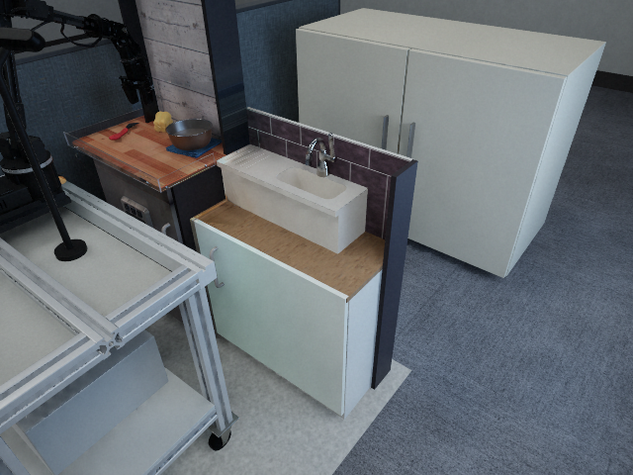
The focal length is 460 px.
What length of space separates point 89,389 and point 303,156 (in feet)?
2.223

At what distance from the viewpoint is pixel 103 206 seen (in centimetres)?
100.5

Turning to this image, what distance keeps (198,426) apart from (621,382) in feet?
3.729

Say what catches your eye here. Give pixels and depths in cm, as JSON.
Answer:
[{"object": "silver metal bowl", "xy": [199, 138], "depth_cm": 116.9}, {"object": "cupboard door", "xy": [303, 341], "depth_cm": 111.6}]

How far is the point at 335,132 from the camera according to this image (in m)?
1.724

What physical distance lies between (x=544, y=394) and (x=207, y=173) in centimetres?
107.1

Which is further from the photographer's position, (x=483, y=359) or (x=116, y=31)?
(x=483, y=359)

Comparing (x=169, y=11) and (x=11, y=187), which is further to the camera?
(x=169, y=11)

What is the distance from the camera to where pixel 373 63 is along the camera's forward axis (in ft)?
4.878

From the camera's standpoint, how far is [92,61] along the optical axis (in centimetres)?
129.1

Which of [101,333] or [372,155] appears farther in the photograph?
[372,155]

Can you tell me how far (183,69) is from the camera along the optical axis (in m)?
1.203

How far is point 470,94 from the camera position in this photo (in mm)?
1335

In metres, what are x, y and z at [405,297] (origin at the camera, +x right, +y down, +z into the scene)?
(0.299, 0.202, 1.562)

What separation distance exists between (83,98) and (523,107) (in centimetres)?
122.3

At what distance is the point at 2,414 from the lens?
24.21 inches

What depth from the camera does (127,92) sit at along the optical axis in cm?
119.1

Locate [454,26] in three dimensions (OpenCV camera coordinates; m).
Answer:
(0.478, -0.732, 1.604)
